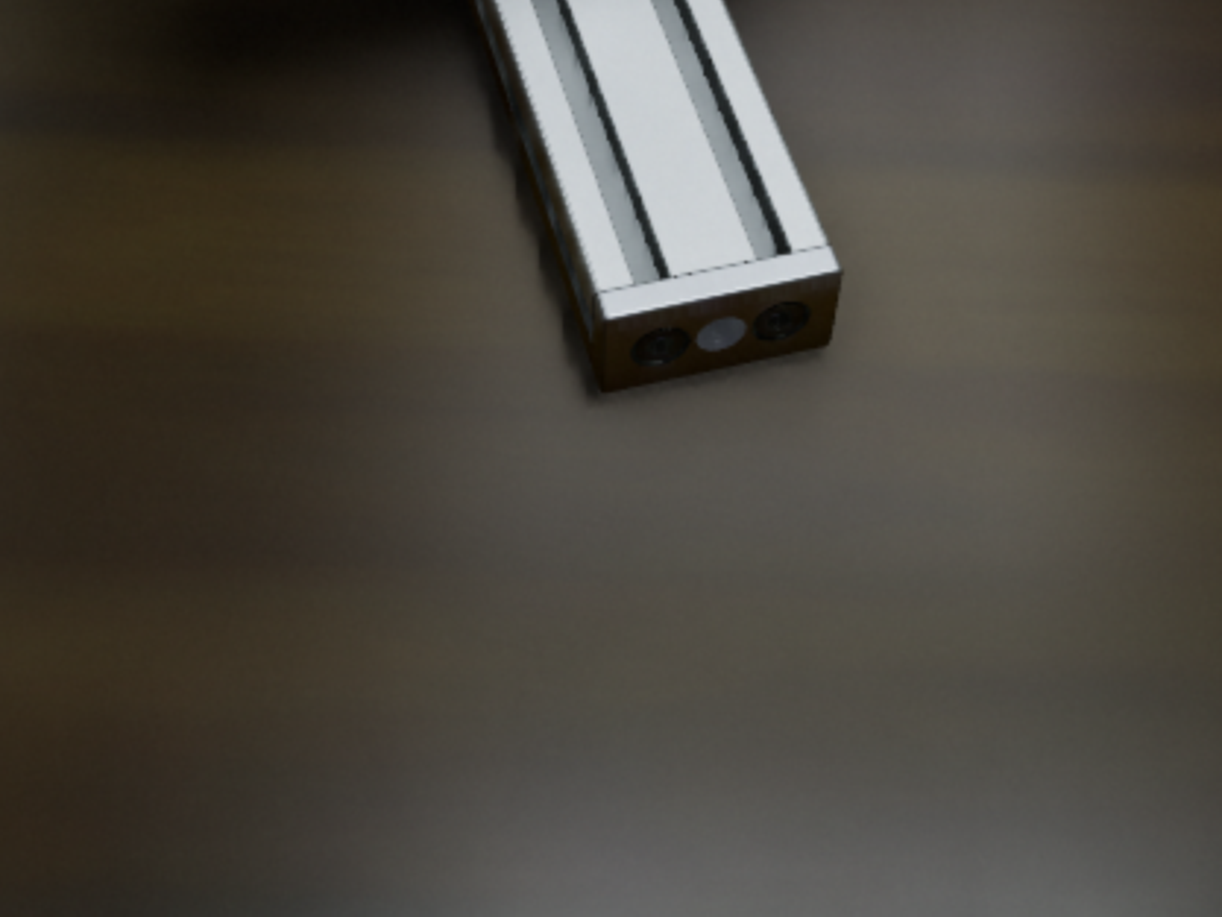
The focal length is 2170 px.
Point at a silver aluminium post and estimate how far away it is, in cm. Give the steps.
Pixel: (698, 244)
Edges: (516, 141), (752, 61)
Span in pixels = √((752 − 516)² + (141 − 61)²) = 249 px
Real span ≈ 6.4 cm
Distance = focal length × real span ÷ span in pixels = 2170 × 6.4 ÷ 249 = 55.8 cm
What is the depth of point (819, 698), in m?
0.478
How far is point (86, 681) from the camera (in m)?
0.477
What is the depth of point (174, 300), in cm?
53.9
